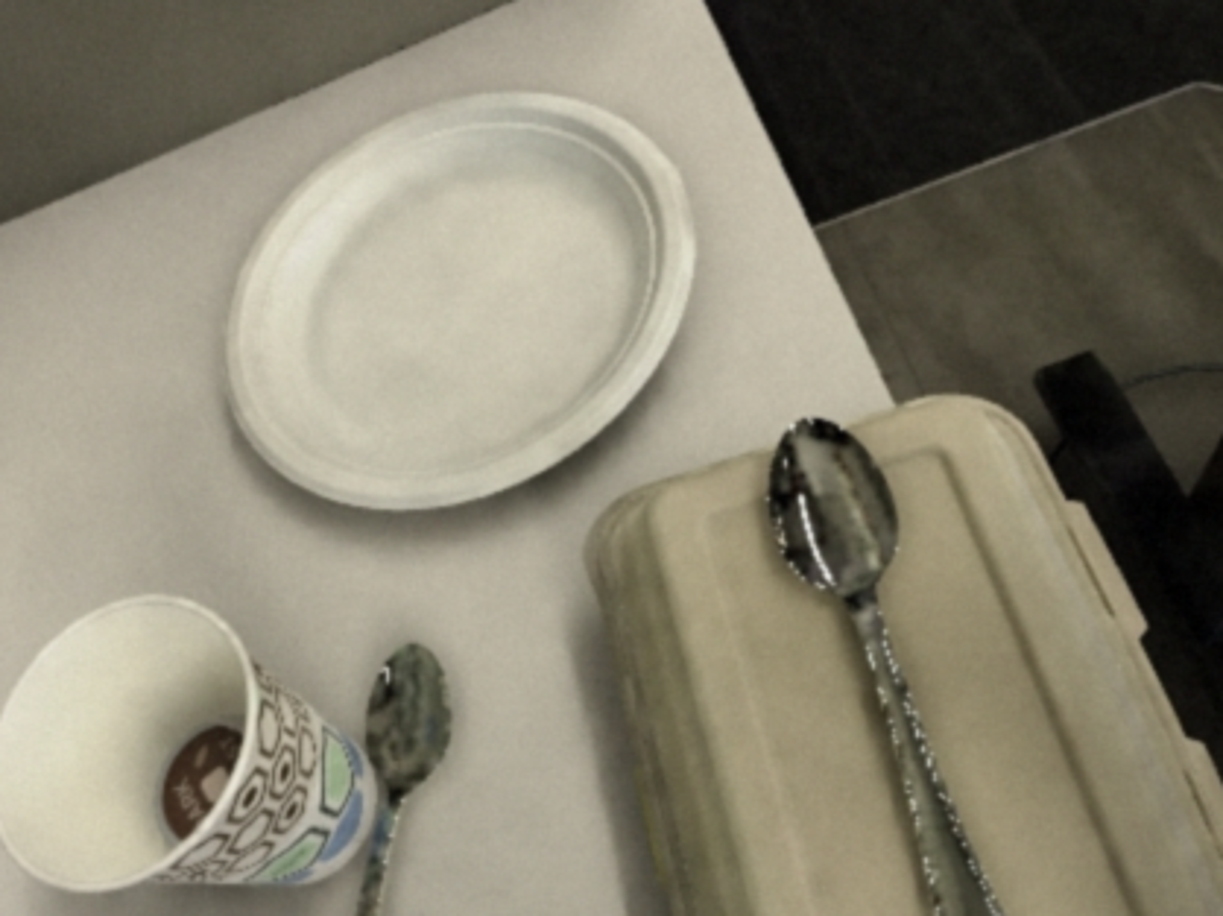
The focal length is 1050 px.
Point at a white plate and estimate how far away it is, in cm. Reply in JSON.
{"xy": [378, 279], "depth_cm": 51.0}
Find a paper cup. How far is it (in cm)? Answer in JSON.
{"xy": [65, 800], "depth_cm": 33.7}
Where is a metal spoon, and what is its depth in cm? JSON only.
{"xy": [847, 537], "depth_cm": 31.8}
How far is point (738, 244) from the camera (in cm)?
46.6
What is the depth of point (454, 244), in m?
0.507
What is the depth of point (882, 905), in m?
0.278
